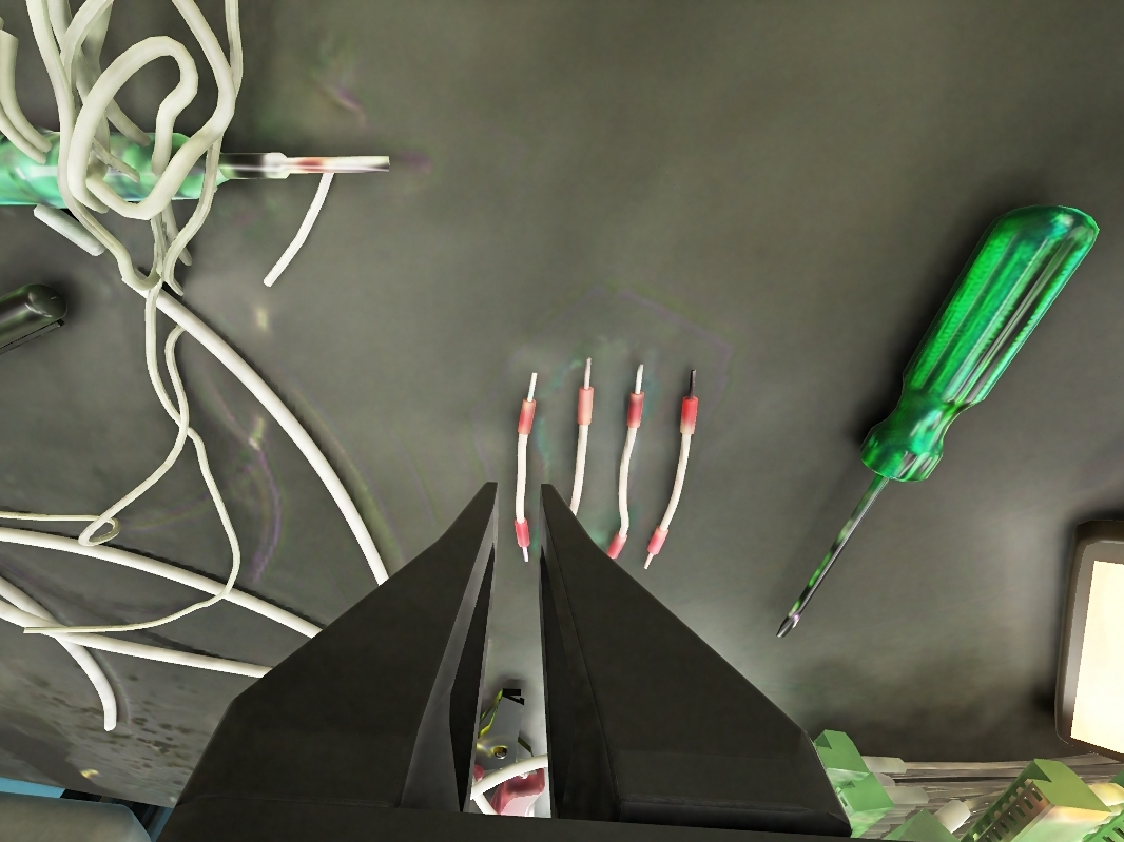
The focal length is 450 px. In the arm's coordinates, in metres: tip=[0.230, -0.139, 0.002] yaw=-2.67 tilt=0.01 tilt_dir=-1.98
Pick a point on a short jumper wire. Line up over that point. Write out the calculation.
Short jumper wire: pixel (524, 415)
Spot straight below the gripper: (519, 454)
Offset right in the image ≈ 0.001 m
Offset up in the image ≈ 0.014 m
Image right, in the arm's axes = (cos(yaw), sin(yaw)) = (cos(-2.67), sin(-2.67)) = (-0.891, -0.454)
Image up, in the arm's axes = (-sin(yaw), cos(yaw)) = (0.454, -0.891)
Move = offset right × image right + offset up × image up = 0.001 × (-0.891, -0.454) + 0.014 × (0.454, -0.891) = (0.005, -0.013) m
Target = tip + move = (0.230, -0.139) + (0.005, -0.013) = (0.235, -0.152) m
Length of the move = √(0.005² + (-0.013)²) = 0.014 m
Lined up to begin with (within 0.02 m)? 0.014 < 0.02, so yes
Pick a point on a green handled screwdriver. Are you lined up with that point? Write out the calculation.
Green handled screwdriver: pixel (952, 371)
Spot straight below the gripper: (519, 454)
Offset right in the image ≈ 0.100 m
Offset up in the image ≈ 0.035 m
Image right, in the arm's axes = (cos(yaw), sin(yaw)) = (cos(-2.67), sin(-2.67)) = (-0.891, -0.454)
Image up, in the arm's axes = (-sin(yaw), cos(yaw)) = (0.454, -0.891)
Move = offset right × image right + offset up × image up = 0.100 × (-0.891, -0.454) + 0.035 × (0.454, -0.891) = (-0.073, -0.077) m
Target = tip + move = (0.230, -0.139) + (-0.073, -0.077) = (0.157, -0.216) m
Length of the move = √((-0.073)² + (-0.077)²) = 0.106 m
Lined up (within 0.02 m)? 0.106 ≥ 0.02, so no
